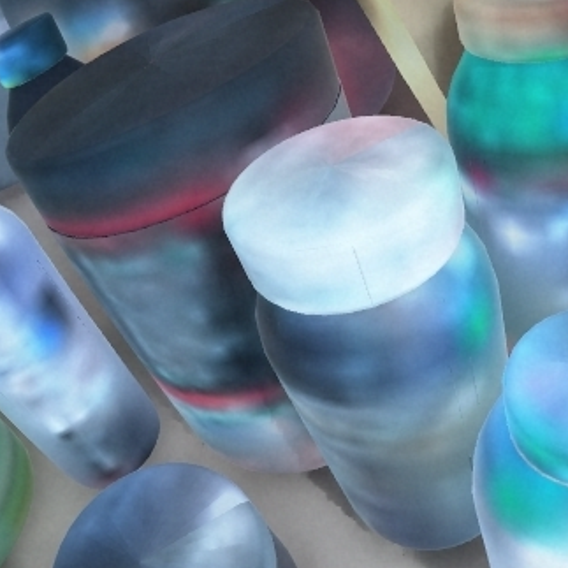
What's the camera's distance to the small white bottle seen at (29, 373)?
[A] 18.2 cm [B] 9.6 cm [C] 2.6 cm [D] 5.0 cm
Answer: A
Along the viewing direction, how far away is the spot at (531, 51)?
[A] 11.8 cm [B] 6.3 cm
Answer: A
Need depth of the spot at (333, 43) from the camera.
[A] 14.5 cm [B] 30.6 cm
Answer: B
